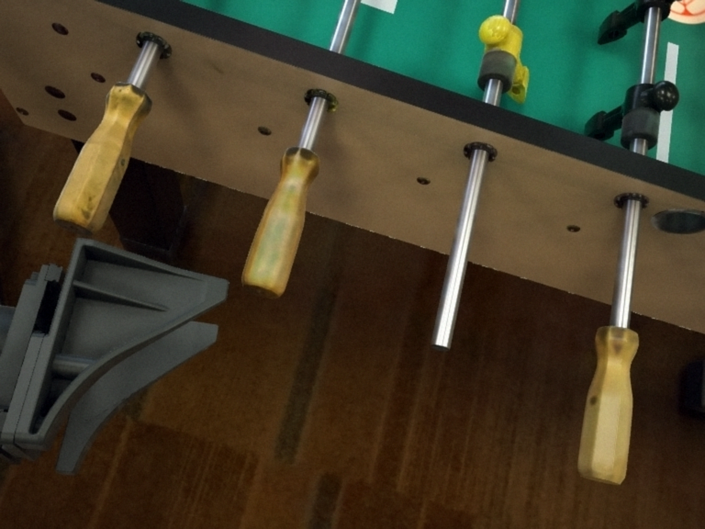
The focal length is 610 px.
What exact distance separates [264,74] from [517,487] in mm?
1070

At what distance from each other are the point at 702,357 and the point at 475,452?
616mm

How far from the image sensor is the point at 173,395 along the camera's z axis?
121.4 cm

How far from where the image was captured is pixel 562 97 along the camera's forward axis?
2.220ft

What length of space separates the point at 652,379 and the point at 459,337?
1.533 ft

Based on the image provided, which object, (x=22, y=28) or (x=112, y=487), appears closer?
(x=22, y=28)

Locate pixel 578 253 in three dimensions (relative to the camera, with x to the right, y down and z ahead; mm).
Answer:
(257, -13, 696)

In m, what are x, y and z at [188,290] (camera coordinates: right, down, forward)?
(-0.089, 0.014, 0.332)

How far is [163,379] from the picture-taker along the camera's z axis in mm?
1219

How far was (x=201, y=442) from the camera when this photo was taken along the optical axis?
3.931ft

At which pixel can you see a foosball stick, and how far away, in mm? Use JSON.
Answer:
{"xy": [604, 412], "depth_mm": 486}

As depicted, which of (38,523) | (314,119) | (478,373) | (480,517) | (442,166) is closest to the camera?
(314,119)

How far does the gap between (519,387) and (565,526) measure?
0.968 ft

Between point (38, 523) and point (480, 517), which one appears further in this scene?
point (480, 517)

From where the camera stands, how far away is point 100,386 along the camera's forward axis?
37.6 cm

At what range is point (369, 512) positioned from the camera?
1216 millimetres

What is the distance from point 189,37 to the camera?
1.647 ft

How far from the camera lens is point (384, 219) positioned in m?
0.746
